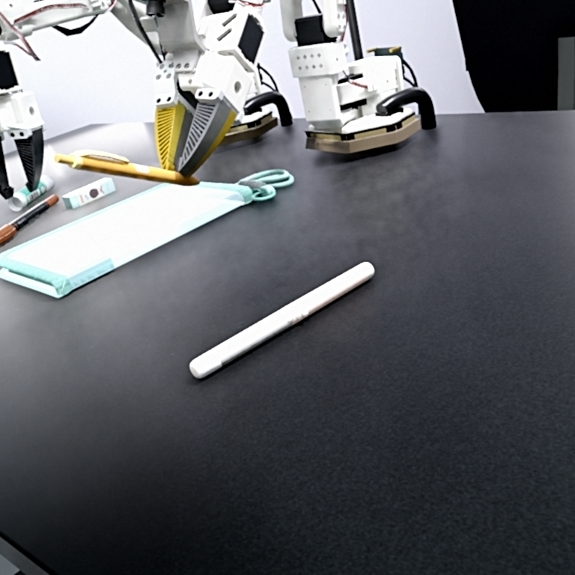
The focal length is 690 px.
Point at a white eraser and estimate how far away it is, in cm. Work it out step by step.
Location: (93, 193)
Endpoints: (64, 204), (112, 183)
Size in the image = √((112 − 64)² + (204 − 183)²) = 52 px
Actual size ≈ 6.0 cm
Distance from the camera = focal length × actual size ÷ size in the image = 690 × 6.0 ÷ 52 = 79.6 cm
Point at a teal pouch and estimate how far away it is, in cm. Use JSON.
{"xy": [150, 227], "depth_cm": 59.7}
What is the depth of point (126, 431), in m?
0.349
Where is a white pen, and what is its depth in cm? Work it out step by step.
Location: (214, 360)
Endpoints: (191, 372), (290, 315)
Size in the image = √((290 − 191)² + (372 − 315)²) = 114 px
Actual size ≈ 6.8 cm
Distance from the camera = focal length × actual size ÷ size in the image = 690 × 6.8 ÷ 114 = 41.2 cm
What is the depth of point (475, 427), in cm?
30.0
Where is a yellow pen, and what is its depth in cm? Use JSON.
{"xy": [105, 168], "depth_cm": 46.1}
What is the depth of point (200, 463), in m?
0.314
